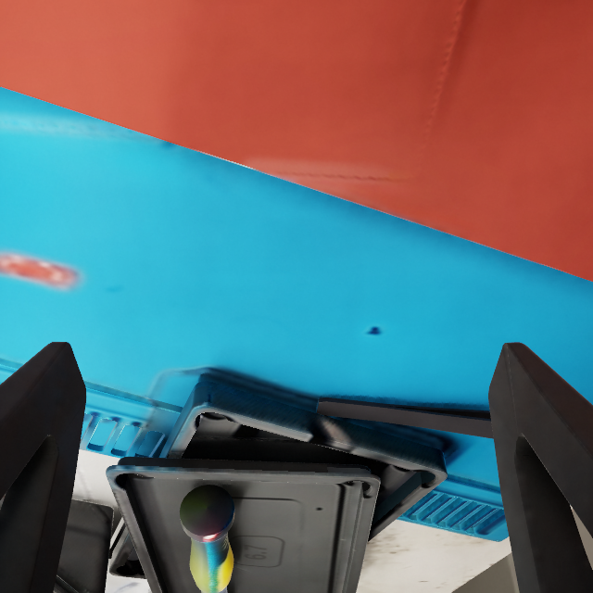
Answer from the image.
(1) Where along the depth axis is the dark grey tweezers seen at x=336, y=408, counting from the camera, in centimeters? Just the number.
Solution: 19.2
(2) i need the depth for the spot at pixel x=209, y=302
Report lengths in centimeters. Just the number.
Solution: 16.6
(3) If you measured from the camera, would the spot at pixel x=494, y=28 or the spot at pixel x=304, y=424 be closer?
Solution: spot at pixel x=494, y=28
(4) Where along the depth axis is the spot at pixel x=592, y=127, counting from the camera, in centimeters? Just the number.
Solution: 12.1
